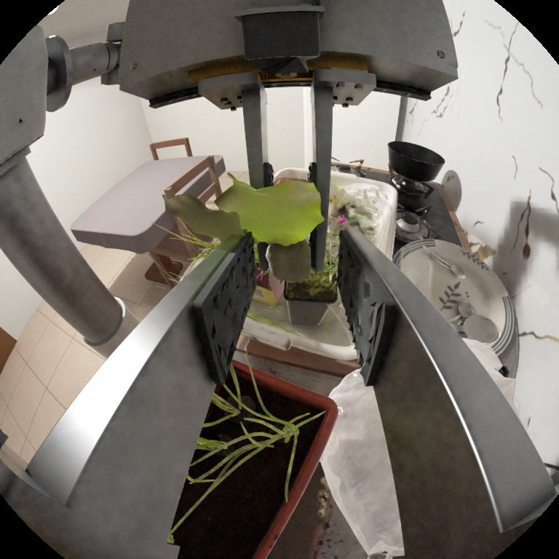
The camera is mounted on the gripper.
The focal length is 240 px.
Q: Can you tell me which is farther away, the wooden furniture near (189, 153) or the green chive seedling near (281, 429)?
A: wooden furniture
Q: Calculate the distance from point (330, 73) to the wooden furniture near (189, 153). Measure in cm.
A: 193.1
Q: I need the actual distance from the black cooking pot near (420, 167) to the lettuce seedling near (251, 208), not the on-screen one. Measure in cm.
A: 70.7
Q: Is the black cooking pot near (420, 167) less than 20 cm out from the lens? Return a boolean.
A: False
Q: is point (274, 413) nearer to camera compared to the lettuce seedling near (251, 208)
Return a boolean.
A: False
